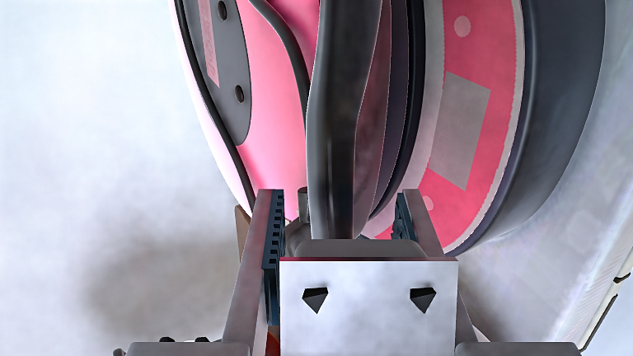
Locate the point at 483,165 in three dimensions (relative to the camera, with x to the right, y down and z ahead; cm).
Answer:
(7.9, -0.6, 22.0)

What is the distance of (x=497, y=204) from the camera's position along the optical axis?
0.223 m

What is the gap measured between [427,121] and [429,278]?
18.1 centimetres

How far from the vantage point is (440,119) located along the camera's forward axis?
0.765ft

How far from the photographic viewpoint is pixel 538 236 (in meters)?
0.268

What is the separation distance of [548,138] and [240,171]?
0.679ft

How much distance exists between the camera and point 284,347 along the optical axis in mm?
72

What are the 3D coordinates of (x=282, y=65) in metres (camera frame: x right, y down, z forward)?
(-0.018, -0.058, 0.239)

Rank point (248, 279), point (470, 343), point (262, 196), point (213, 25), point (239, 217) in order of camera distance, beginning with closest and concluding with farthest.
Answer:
point (470, 343)
point (248, 279)
point (262, 196)
point (213, 25)
point (239, 217)

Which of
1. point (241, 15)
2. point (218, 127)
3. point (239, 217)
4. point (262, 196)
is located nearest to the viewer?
point (262, 196)

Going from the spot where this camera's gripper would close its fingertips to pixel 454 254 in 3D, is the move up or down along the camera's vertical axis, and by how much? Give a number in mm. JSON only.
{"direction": "down", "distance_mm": 29}

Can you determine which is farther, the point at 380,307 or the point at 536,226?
the point at 536,226

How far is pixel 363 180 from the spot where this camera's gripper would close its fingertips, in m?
0.070

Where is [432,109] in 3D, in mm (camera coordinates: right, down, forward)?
(59, -35, 235)

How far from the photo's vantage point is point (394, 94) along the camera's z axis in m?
0.227

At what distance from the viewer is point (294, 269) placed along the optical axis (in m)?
0.070

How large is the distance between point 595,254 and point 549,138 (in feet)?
0.248

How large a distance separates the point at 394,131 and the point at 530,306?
14.8 cm

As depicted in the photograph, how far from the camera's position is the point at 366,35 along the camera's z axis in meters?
0.152

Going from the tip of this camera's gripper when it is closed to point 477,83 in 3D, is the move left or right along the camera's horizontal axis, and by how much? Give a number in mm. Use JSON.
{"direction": "right", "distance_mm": 64}

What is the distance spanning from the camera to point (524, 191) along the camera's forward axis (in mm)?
225

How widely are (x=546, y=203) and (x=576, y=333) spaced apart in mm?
97

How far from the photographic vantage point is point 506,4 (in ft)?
0.603

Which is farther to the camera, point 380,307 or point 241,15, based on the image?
point 241,15

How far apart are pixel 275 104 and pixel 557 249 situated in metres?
0.177

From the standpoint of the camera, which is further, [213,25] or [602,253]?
[213,25]

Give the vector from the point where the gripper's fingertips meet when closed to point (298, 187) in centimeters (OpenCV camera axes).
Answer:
(-1.8, -0.8, 10.3)
